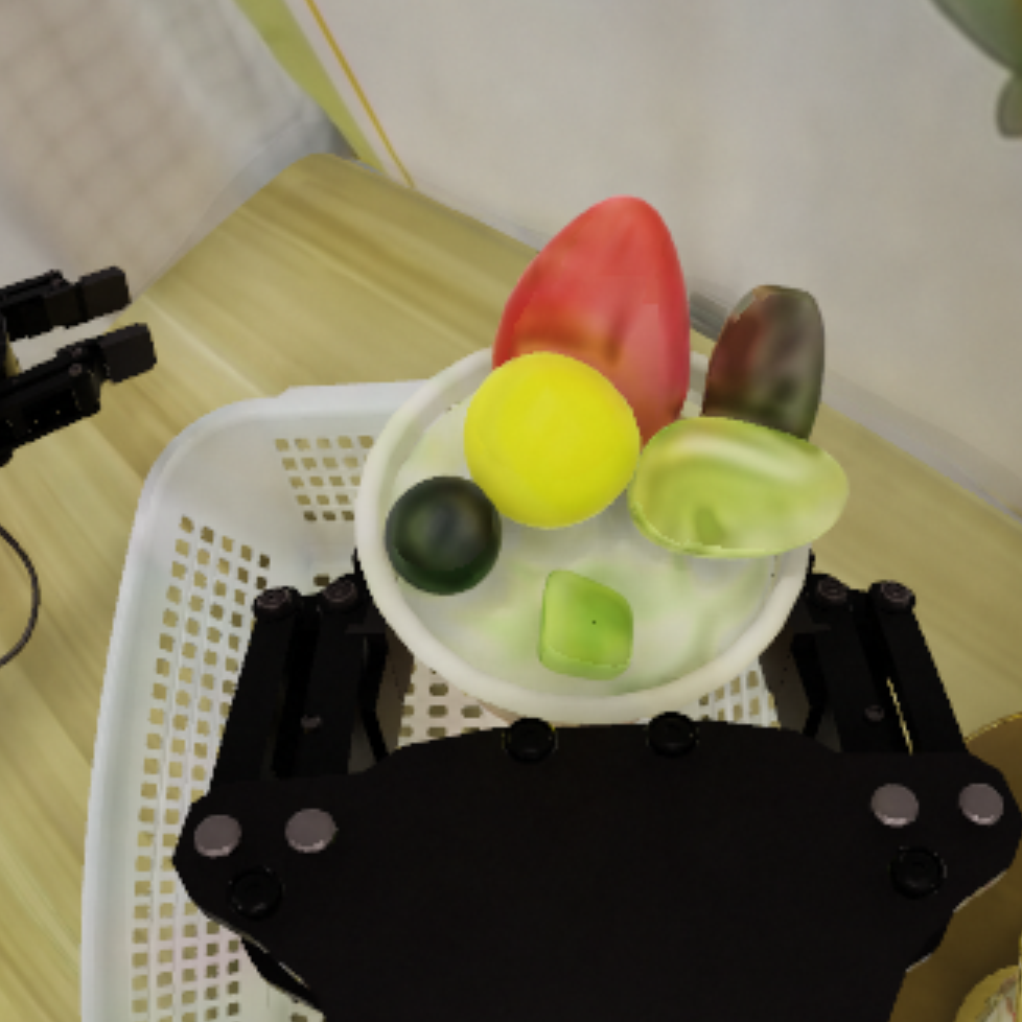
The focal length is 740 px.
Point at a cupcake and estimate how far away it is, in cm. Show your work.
Pixel: (584, 528)
Edges: (445, 679), (796, 288)
Apparent size = √((796 − 445)² + (679 − 288)²) = 525 px
Physical size ≈ 6.7 cm
Depth = focal length × physical size ÷ apparent size = 740 × 6.7 ÷ 525 = 9.4 cm
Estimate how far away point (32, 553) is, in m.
0.379
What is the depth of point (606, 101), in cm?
32.2
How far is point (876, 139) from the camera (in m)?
0.226
